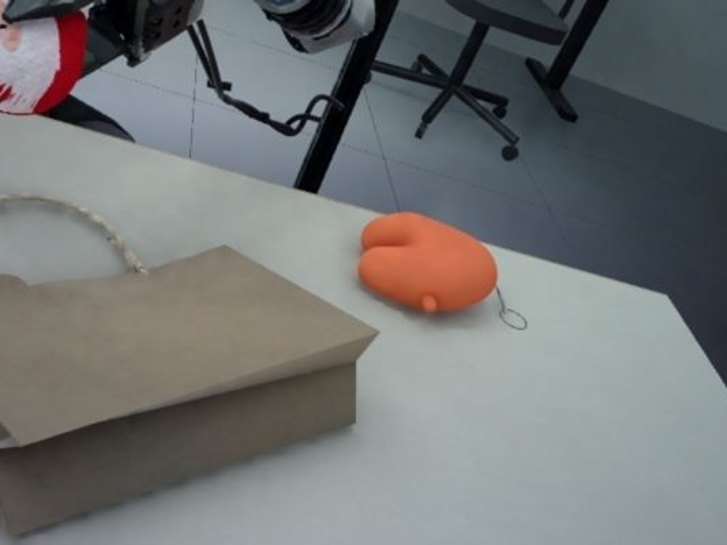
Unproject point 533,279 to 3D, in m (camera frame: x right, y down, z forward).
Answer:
(0.148, 0.007, 0.785)

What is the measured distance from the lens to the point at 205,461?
0.464m

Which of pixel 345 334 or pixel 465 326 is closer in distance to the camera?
pixel 345 334

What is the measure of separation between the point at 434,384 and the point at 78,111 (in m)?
0.496

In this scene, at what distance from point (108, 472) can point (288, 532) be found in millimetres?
94

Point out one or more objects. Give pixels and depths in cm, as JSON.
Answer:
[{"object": "brown paper bag", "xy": [175, 345], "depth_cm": 46.1}, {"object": "orange plush toy", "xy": [438, 255], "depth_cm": 65.8}]

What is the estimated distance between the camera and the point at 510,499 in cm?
54.2

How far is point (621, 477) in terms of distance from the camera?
1.976 feet

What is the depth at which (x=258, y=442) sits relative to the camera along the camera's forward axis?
1.599 feet

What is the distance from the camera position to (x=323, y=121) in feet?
5.432

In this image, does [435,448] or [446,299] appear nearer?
[435,448]

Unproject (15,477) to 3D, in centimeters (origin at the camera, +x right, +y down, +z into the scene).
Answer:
(-15.3, 9.0, 40.2)

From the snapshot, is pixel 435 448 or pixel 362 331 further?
pixel 435 448

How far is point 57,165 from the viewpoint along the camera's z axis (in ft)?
2.106

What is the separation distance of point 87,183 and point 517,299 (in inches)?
13.71

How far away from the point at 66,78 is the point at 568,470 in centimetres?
38.4

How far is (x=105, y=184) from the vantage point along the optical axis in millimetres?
646

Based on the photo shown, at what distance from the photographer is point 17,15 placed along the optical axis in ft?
1.432
